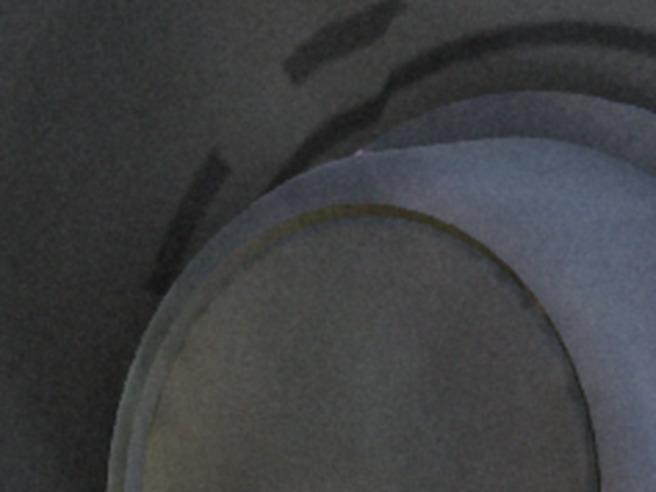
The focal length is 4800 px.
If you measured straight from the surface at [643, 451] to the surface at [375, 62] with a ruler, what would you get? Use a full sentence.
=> Measured point to point, the surface at [643, 451] and the surface at [375, 62] are 0.055 metres apart.
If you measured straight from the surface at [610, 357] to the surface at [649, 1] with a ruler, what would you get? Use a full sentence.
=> Measured point to point, the surface at [610, 357] and the surface at [649, 1] are 0.037 metres apart.
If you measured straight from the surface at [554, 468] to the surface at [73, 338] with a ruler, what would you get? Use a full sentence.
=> Measured point to point, the surface at [554, 468] and the surface at [73, 338] are 0.069 metres apart.
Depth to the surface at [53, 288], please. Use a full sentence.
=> The surface at [53, 288] has a depth from the camera of 0.389 metres.
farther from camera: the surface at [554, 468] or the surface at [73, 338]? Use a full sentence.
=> Of the surface at [554, 468] and the surface at [73, 338], the one sitting further away is the surface at [73, 338].
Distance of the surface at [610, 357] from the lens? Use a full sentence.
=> The surface at [610, 357] appears at a camera distance of 0.328 metres.
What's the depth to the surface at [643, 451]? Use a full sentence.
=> The camera sees the surface at [643, 451] at a depth of 0.326 metres.
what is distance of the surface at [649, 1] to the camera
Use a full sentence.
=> The surface at [649, 1] appears at a camera distance of 0.354 metres.
